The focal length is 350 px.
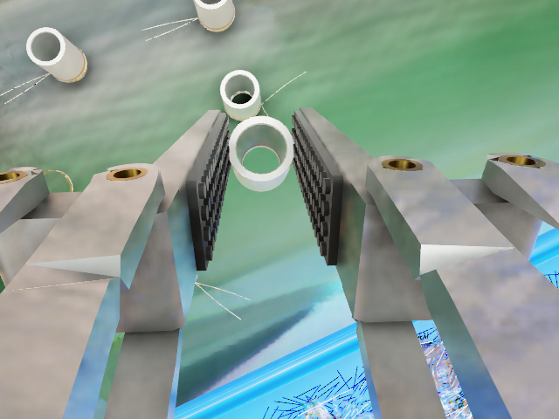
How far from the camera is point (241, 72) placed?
21.8 centimetres

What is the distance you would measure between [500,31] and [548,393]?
12.28 inches

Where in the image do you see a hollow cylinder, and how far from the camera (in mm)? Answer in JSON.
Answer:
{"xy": [67, 60], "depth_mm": 220}

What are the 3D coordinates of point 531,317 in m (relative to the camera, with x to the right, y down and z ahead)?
(0.017, 0.007, 0.024)

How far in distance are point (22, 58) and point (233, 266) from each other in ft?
0.702

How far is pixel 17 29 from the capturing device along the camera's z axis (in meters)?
0.245

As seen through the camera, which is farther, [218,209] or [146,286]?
[218,209]

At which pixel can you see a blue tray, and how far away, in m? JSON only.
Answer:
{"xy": [340, 345], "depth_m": 0.201}

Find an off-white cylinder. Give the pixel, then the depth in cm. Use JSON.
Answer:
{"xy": [252, 127], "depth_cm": 13.0}

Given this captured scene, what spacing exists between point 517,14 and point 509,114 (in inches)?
2.88

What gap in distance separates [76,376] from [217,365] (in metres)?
0.250

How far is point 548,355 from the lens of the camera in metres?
0.022

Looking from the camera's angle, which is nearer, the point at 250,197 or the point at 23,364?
the point at 23,364

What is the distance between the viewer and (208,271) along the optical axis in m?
0.247

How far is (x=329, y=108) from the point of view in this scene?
253mm

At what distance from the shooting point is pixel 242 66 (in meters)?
0.251

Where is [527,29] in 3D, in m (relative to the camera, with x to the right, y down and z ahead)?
(0.178, -0.130, 0.260)

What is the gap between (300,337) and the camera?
0.249 m

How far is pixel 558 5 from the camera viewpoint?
0.261 meters

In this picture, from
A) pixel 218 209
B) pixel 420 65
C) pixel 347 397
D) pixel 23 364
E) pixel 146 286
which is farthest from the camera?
pixel 420 65
